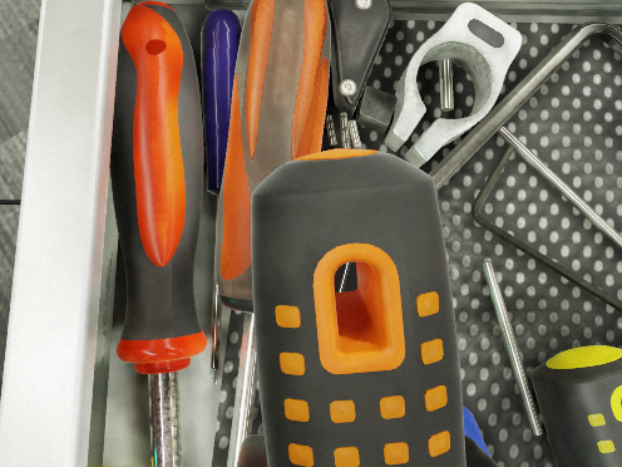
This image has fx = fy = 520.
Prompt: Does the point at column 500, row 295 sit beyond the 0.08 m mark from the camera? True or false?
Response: true

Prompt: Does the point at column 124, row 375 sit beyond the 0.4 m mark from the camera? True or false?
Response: false

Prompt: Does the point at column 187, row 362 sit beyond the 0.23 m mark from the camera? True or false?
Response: false

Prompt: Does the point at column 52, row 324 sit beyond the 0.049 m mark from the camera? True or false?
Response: true

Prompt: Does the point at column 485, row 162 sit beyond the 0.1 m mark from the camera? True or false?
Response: true

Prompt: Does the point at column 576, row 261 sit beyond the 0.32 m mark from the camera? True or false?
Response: false

